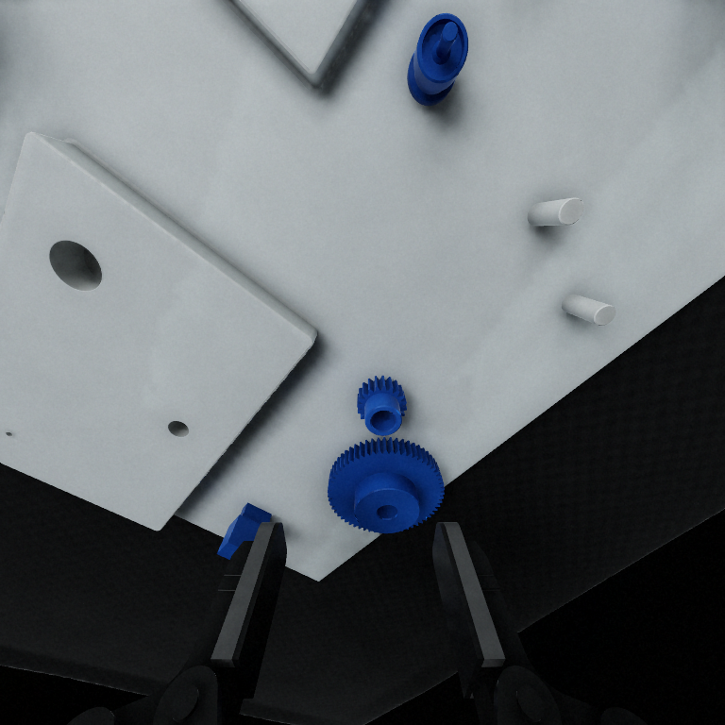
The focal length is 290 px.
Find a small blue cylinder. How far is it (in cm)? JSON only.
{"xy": [451, 38], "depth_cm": 7.0}
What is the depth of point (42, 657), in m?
0.264
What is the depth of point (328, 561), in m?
0.194
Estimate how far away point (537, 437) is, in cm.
15.9
